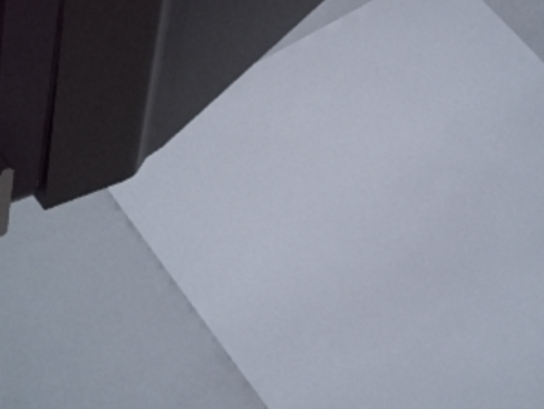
- Check which of the spot at pixel <66, 2> and the spot at pixel <477, 245> is farther from the camera.
- The spot at pixel <477, 245>
- distance camera the spot at pixel <318, 106>
- 310 mm
- What's the range from the camera to the spot at pixel <221, 335>?
- 279 mm
